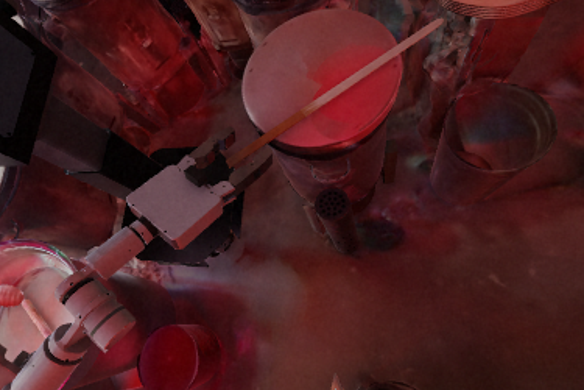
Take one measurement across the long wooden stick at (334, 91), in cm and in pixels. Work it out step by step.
Real size ≈ 59.3 cm
Edge pixels: (227, 164), (443, 19)
Size in pixels = sqrt((443 - 227)^2 + (164 - 19)^2) = 260 px
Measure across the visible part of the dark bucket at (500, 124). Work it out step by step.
Real size ≈ 30.0 cm
Edge pixels: (457, 98), (512, 177)
Size in pixels = sqrt((512 - 457)^2 + (177 - 98)^2) = 96 px
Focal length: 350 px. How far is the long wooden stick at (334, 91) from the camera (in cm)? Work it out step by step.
Depth = focal length * real size / size in pixels = 350 * 59.3 / 260 = 79.8 cm
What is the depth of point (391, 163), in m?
1.327
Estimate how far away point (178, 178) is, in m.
0.715
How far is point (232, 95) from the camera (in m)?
1.887
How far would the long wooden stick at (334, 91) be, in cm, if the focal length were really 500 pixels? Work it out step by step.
Depth = focal length * real size / size in pixels = 500 * 59.3 / 260 = 114.0 cm
